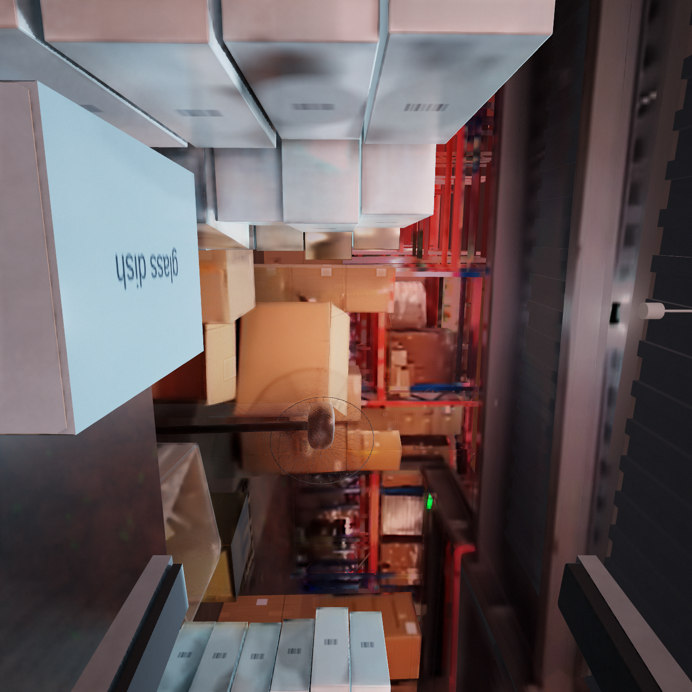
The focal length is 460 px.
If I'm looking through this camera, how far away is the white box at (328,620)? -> About 870 mm
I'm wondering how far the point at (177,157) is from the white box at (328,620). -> About 838 mm
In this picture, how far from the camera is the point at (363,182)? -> About 394 mm
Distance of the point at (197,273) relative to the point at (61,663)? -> About 607 mm
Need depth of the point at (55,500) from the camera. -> About 607 mm
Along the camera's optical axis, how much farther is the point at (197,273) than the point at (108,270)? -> About 140 mm
